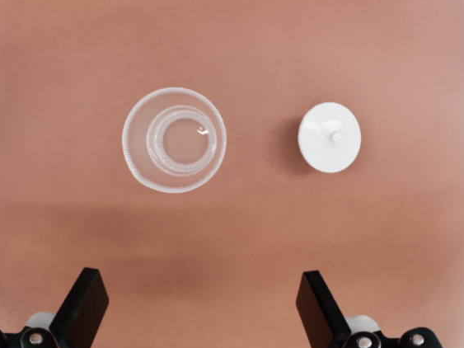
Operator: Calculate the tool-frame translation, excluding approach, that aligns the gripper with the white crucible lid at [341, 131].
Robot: 3.9 inches right, 2.2 inches up
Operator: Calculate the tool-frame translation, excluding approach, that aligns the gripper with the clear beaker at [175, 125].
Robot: 0.8 inches left, 2.3 inches up
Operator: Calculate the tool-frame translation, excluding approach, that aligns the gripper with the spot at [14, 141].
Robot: 7.7 inches left, 1.6 inches up
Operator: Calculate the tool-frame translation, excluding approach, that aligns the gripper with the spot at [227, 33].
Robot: 0.8 inches right, 5.3 inches up
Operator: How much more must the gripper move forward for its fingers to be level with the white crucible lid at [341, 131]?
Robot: 2.9 inches
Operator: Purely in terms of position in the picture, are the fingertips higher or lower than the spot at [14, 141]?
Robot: lower
